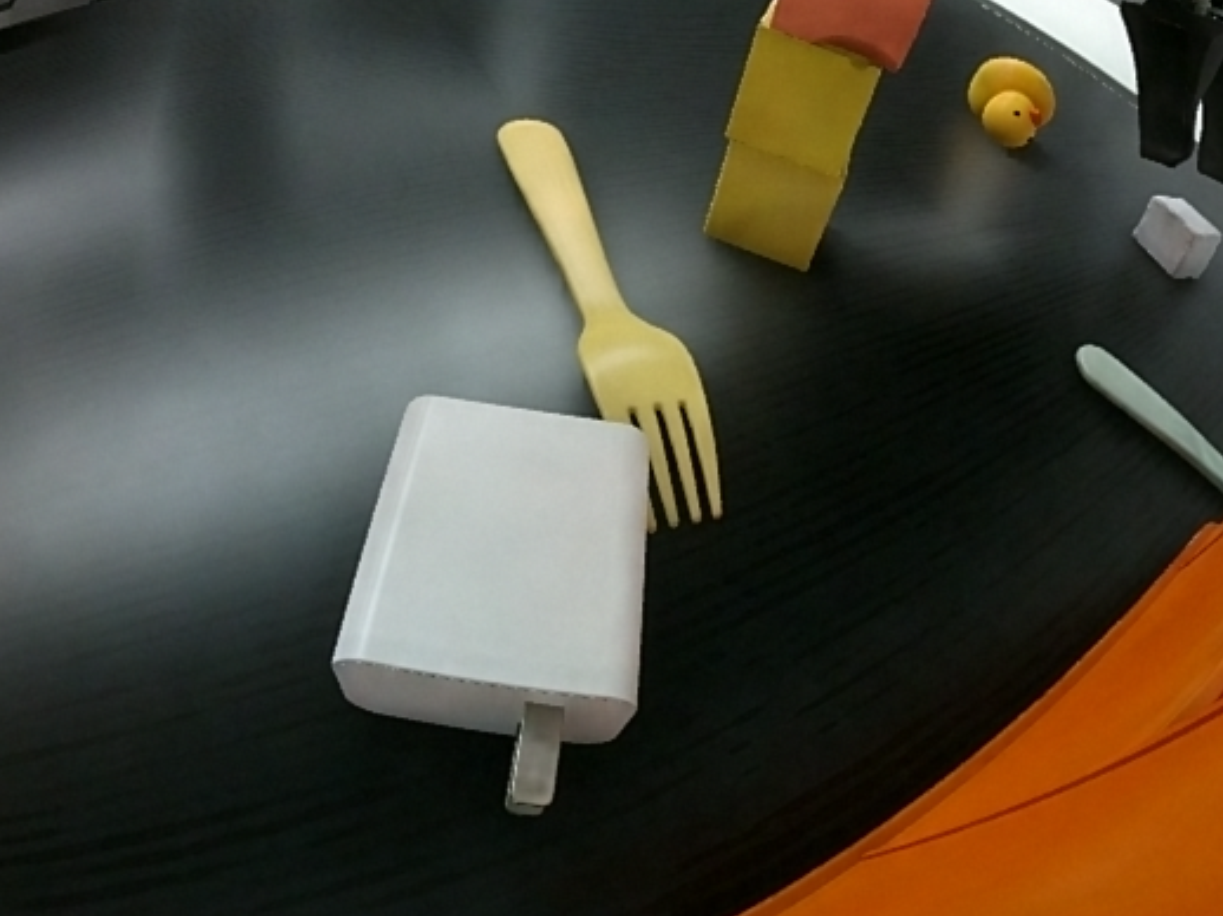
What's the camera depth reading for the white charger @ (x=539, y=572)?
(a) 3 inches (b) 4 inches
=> b
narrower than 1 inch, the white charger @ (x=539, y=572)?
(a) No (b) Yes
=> a
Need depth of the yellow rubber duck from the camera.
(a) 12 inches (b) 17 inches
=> a
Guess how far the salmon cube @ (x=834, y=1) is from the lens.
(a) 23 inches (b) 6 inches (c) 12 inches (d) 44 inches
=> b
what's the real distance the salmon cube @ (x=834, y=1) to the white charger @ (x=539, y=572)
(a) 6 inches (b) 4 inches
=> a
